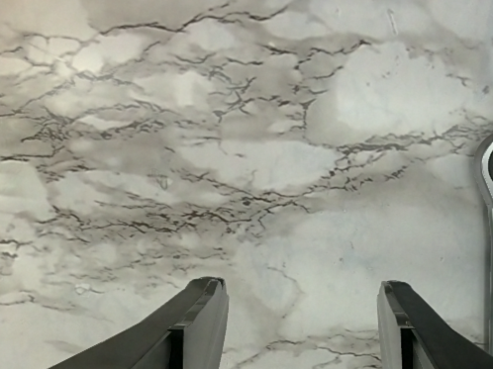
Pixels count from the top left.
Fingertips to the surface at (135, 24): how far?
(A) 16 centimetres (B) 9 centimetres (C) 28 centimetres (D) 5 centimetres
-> A
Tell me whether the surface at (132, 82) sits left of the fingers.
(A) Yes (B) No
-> A
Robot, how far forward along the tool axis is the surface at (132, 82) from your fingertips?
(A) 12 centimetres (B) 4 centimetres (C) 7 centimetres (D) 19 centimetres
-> A
